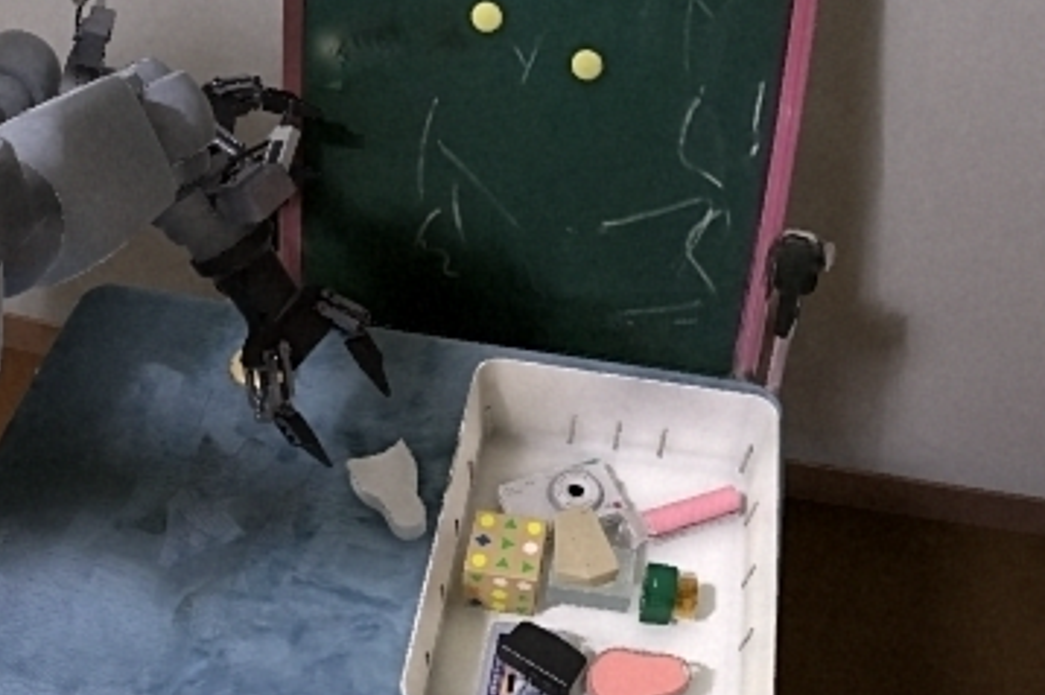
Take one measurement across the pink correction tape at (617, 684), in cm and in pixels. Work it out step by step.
Real span ≈ 7.2 cm
Edges: (587, 681), (688, 681)
Span in the image = 688 - 587 = 101 px
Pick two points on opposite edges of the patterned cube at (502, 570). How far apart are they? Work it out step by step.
Real span ≈ 7.6 cm
Edges: (496, 610), (512, 514)
Span in the image = sqrt((512 - 496)^2 + (610 - 514)^2) = 97 px
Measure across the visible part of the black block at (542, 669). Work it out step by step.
Real span ≈ 6.2 cm
Edges: (502, 642), (574, 690)
Span in the image = sqrt((574 - 502)^2 + (690 - 642)^2) = 87 px
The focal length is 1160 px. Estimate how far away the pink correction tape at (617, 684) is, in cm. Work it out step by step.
Depth = focal length * real span / span in the image = 1160 * 7.2 / 101 = 82.7 cm
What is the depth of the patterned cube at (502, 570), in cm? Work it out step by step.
Depth = focal length * real span / span in the image = 1160 * 7.6 / 97 = 90.9 cm
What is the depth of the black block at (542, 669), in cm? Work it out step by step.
Depth = focal length * real span / span in the image = 1160 * 6.2 / 87 = 82.7 cm
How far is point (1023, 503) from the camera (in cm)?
173.1
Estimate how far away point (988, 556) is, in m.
1.753
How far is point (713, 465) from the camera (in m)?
0.989
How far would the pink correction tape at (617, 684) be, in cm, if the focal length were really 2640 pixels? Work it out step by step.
Depth = focal length * real span / span in the image = 2640 * 7.2 / 101 = 188.2 cm
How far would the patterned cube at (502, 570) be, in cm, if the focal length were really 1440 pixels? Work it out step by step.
Depth = focal length * real span / span in the image = 1440 * 7.6 / 97 = 112.8 cm
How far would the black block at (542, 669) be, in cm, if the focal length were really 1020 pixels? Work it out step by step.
Depth = focal length * real span / span in the image = 1020 * 6.2 / 87 = 72.7 cm
